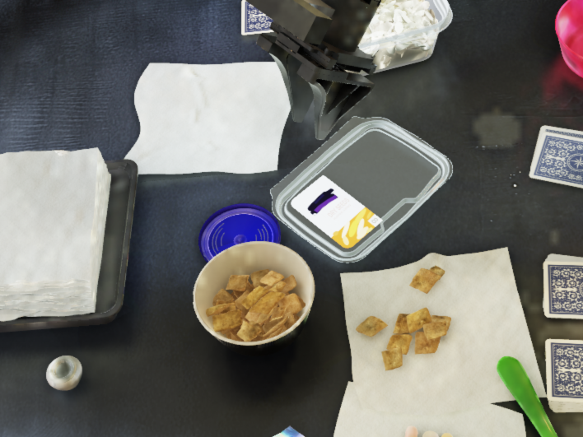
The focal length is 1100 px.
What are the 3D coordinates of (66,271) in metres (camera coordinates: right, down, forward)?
(-0.214, 0.051, 1.031)

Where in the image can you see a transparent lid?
(370, 175)

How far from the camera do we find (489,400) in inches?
39.04

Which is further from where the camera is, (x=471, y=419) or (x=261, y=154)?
(x=261, y=154)

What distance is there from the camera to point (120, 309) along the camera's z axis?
3.492ft

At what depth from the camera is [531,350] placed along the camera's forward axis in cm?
101.5

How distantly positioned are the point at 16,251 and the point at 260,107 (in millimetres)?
337

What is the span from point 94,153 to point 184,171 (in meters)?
0.11

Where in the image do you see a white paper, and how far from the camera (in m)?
[480, 292], 1.059 m

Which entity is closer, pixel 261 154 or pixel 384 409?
pixel 384 409

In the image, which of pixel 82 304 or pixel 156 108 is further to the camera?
pixel 156 108

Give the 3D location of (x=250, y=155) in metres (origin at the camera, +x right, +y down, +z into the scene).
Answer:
(-0.045, -0.068, 1.197)

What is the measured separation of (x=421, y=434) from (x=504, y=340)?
0.400 feet

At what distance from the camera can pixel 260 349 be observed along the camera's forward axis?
3.278 feet

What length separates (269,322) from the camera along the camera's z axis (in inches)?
40.23

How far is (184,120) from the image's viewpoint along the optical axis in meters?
1.24

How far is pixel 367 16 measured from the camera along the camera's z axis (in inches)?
40.66

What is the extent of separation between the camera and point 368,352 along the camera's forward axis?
1.03m

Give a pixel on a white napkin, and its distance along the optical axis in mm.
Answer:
[187,125], 1235 mm

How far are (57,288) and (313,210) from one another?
0.907 ft
